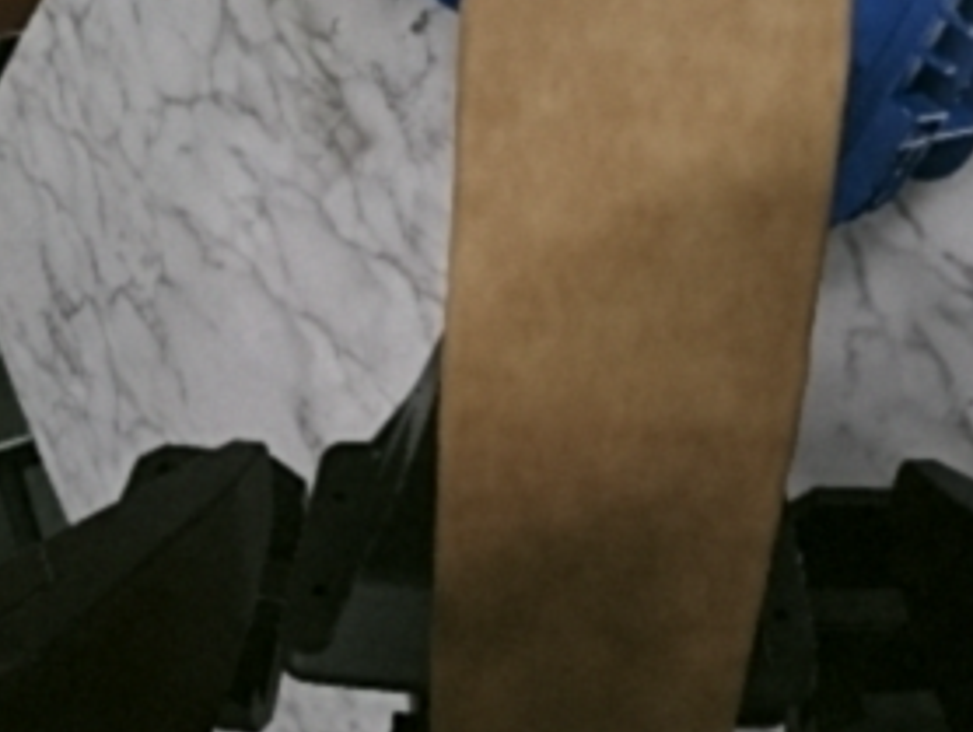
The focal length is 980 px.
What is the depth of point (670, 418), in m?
0.09
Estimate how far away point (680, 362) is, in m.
0.08
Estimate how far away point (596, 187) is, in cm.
7.9
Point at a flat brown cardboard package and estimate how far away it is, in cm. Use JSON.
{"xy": [652, 285], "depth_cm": 8.1}
